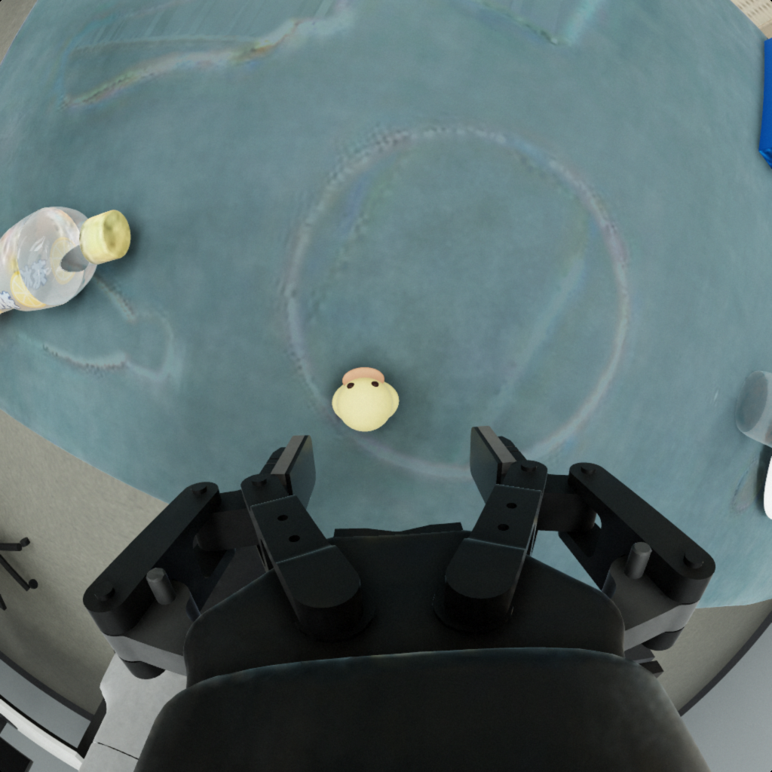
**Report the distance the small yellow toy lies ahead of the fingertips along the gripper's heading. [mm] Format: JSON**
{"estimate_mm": 43}

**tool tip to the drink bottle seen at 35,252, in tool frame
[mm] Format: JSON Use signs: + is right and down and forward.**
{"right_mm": -200, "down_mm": -104, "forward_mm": 12}

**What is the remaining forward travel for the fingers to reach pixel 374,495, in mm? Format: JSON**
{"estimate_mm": 73}

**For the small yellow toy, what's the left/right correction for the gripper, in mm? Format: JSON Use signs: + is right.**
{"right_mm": -16}

